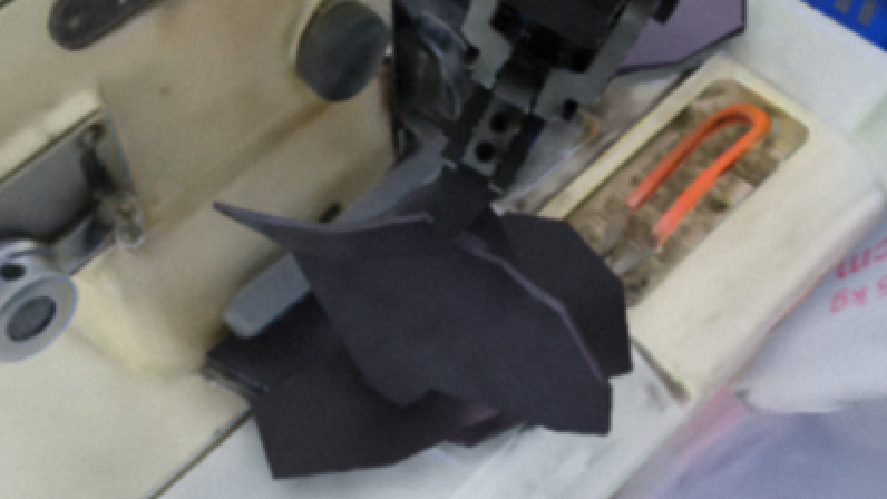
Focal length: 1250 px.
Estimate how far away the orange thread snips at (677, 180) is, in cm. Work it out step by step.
Real size ≈ 2.4 cm
Edge pixels: (659, 164), (699, 200)
Size in pixels = √((699 − 659)² + (200 − 164)²) = 54 px
Depth = focal length × real size / size in pixels = 1250 × 2.4 / 54 = 55.6 cm
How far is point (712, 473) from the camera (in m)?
0.611
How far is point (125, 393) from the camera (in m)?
0.519
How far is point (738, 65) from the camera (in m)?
0.590
